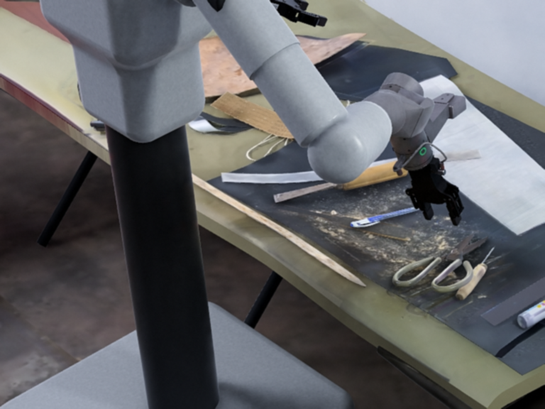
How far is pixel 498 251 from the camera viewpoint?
321.9 cm

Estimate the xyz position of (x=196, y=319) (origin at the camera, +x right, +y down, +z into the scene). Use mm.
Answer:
(-129, 197, 3236)

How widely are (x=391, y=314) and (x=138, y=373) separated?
1.954 feet

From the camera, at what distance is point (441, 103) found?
10.172ft

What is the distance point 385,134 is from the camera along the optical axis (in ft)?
9.025

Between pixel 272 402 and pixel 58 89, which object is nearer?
pixel 272 402

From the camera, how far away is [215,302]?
4.068m

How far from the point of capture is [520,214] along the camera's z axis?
3299 mm

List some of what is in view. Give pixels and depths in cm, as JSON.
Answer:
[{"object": "scissors", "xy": [458, 253], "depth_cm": 319.8}, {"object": "brown sandpaper strip", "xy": [230, 101], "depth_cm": 364.8}, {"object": "wood handled awl", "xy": [464, 292], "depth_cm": 310.2}, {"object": "long grey strip", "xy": [265, 180], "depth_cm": 346.4}, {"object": "dark grey strap", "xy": [199, 126], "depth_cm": 359.7}, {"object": "beige wooden strip", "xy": [297, 239], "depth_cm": 326.5}]

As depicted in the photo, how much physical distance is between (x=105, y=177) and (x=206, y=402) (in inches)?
50.18

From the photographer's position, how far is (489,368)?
2969 millimetres

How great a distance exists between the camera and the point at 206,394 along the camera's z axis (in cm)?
332.7

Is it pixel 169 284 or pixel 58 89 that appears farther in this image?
pixel 58 89

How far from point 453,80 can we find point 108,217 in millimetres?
1024

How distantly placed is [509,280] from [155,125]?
65.9 centimetres

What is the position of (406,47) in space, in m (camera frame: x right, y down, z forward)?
(0.271, -0.318, 3.822)

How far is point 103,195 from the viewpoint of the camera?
444.1cm

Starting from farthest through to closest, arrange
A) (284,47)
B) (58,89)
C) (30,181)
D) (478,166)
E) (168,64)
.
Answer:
1. (30,181)
2. (58,89)
3. (478,166)
4. (168,64)
5. (284,47)
